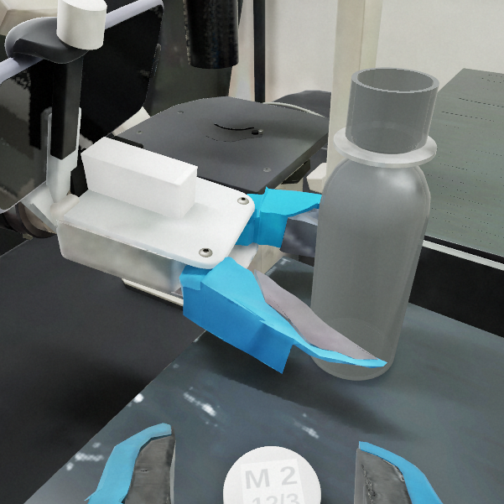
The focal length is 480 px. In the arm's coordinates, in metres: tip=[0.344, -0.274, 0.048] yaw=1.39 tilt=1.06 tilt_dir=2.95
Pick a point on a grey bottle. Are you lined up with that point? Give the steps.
Grey bottle: pixel (358, 222)
Where the gripper would land if it went straight down: (267, 474)
Offset right in the picture ≈ 0.039 m
Offset up in the picture ≈ 0.073 m
Picture right, in the arm's axes = (cos(yaw), sin(yaw)) = (cos(1.39), sin(1.39)) = (0.180, 0.984)
Picture up, in the arm's axes = (-sin(yaw), cos(yaw)) = (-0.984, 0.180)
Move = offset right × picture right + offset up × picture up = 0.039 × (0.180, 0.984) + 0.073 × (-0.984, 0.180) = (-0.065, 0.052) m
Target = tip + move = (0.344, -0.274) + (-0.065, 0.052) = (0.279, -0.222) m
Length of the move = √((-0.065)² + 0.052²) = 0.083 m
Lined up (within 0.02 m)? 0.083 ≥ 0.02, so no
